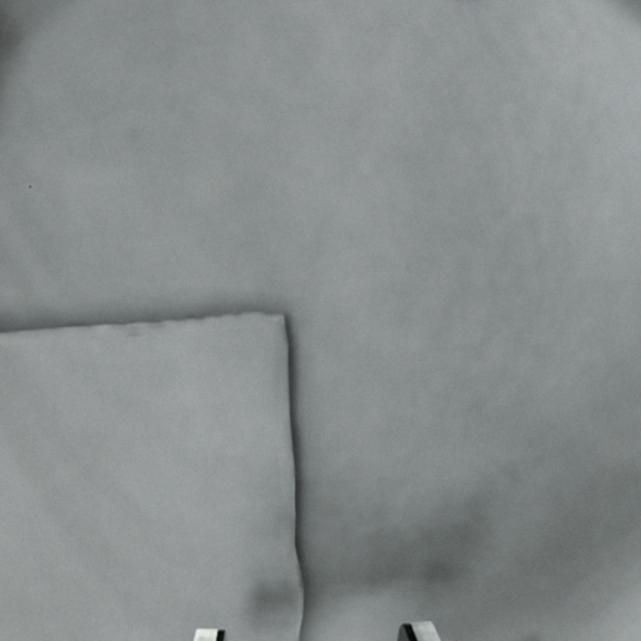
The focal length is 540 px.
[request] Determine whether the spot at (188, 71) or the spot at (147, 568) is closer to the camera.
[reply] The closer one is the spot at (188, 71).
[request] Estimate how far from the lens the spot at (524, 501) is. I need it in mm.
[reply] The spot at (524, 501) sits about 138 mm away.
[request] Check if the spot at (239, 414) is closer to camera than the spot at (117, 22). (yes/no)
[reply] No
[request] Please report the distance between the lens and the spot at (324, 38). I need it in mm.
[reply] Around 99 mm.
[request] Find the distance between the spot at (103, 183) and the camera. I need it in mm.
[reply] Depth: 103 mm.
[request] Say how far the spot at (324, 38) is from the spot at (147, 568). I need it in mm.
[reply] 136 mm or so.
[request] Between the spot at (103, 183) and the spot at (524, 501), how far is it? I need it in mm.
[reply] Straight line: 134 mm.
